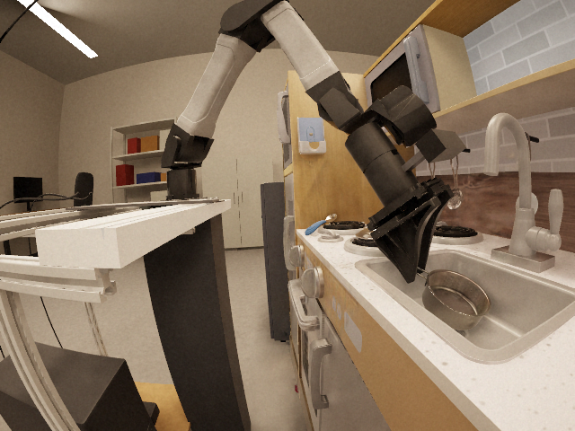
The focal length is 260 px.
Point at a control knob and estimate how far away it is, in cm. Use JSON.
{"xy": [307, 285], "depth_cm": 43.3}
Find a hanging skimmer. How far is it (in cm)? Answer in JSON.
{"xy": [459, 204], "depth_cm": 47.7}
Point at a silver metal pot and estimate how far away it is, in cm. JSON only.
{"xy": [442, 285], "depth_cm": 31.8}
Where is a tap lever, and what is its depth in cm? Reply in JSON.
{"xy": [555, 194], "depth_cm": 19.0}
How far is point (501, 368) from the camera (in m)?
0.10
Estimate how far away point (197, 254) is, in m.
0.45
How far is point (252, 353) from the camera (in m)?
1.07
